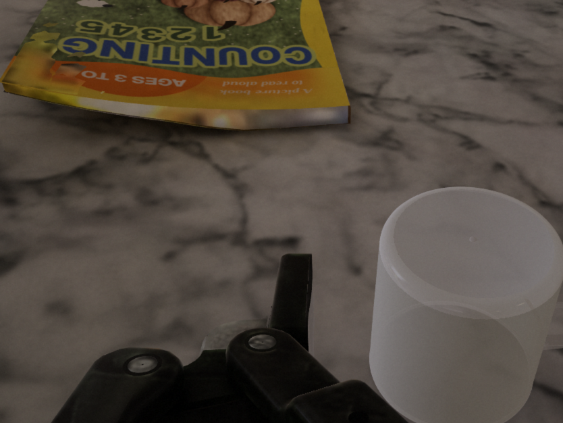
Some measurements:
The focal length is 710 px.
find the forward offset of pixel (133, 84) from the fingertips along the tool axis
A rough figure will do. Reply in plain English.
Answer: Pixel (133, 84): 13 cm.
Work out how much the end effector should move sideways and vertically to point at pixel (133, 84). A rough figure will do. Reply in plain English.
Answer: Move 10 cm left and 2 cm up.
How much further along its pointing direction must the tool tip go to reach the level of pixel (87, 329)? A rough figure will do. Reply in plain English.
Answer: Estimated 3 cm.
